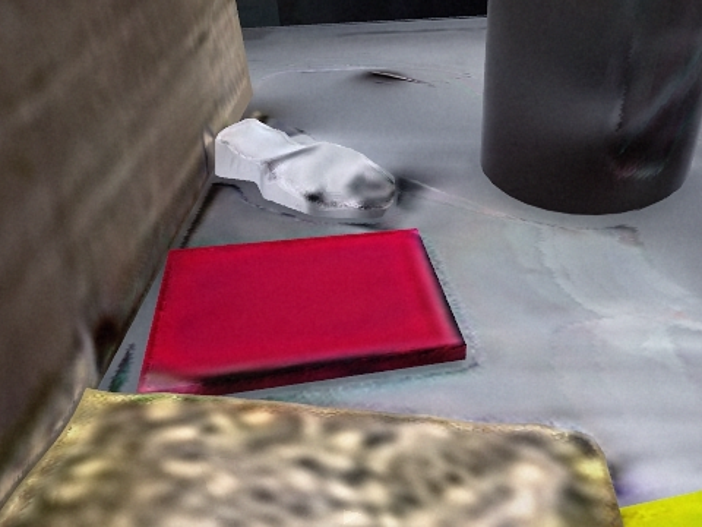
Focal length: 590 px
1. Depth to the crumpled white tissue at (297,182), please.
291 mm
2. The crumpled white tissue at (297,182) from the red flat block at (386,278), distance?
82 mm
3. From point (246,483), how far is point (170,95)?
188 mm
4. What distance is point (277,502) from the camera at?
150 mm
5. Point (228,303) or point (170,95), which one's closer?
point (228,303)
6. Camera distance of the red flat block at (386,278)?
235 mm
